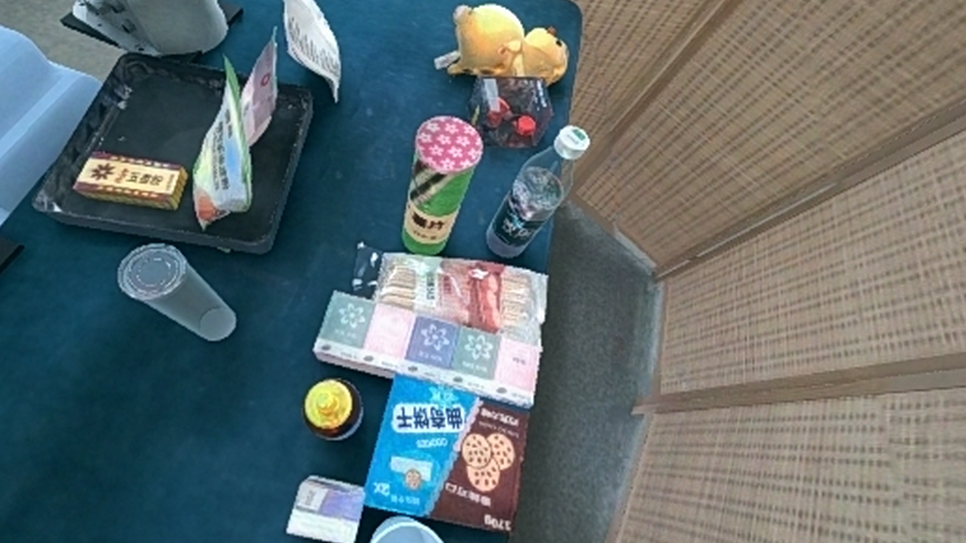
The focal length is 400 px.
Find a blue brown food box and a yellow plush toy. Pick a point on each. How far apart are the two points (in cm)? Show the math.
Blue brown food box: at (461, 463), depth ≈ 43.6 cm
Yellow plush toy: at (502, 36), depth ≈ 65.2 cm
Gap across the image ≈ 59.2 cm
Depth gap = 65.2 − 43.6 = 21.6 cm
Straight-line distance = √(gap across the image² + depth gap²) = √(59.2² + 21.6²) = 63.0 cm
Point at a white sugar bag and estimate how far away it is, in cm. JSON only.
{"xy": [302, 14], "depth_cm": 55.0}
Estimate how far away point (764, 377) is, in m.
0.94
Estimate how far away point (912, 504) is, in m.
0.58
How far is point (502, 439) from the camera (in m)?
0.45
